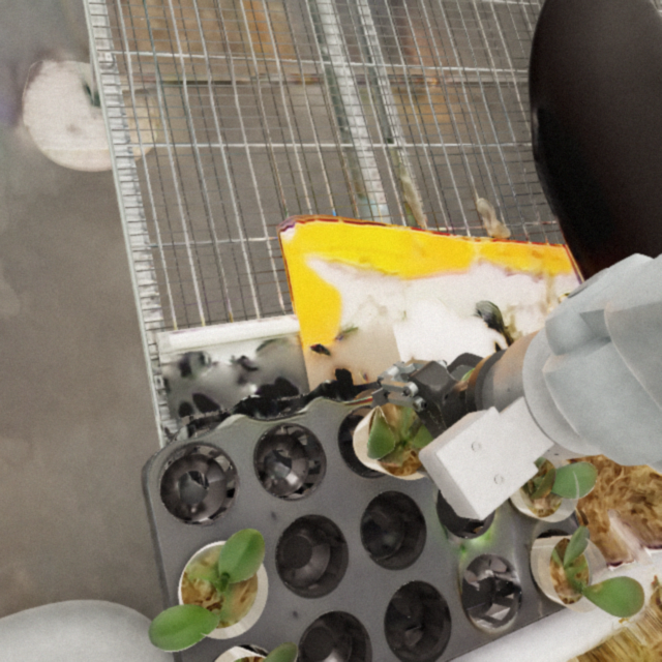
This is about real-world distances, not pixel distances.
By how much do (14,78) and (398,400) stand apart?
1.270 m

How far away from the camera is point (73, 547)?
113.0 cm

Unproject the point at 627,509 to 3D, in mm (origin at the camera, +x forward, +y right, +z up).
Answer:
(810, 387, -233)

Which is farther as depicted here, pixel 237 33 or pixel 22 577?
pixel 237 33

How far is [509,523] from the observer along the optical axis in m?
0.673

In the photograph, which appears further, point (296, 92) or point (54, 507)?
point (296, 92)

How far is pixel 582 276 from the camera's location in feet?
2.922

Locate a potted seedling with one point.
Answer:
(234, 565)

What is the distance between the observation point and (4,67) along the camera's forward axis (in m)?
1.328

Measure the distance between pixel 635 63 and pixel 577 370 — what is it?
92.5cm

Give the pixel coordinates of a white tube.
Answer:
(167, 345)

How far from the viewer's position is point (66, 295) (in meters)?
1.244

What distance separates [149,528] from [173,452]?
69 millimetres

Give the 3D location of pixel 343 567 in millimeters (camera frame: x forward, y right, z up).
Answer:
(602, 13, -229)

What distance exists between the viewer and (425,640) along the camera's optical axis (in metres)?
0.638

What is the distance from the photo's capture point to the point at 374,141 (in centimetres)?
158.4

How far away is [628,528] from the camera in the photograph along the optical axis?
80.1 cm

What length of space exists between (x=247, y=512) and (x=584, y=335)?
397 mm
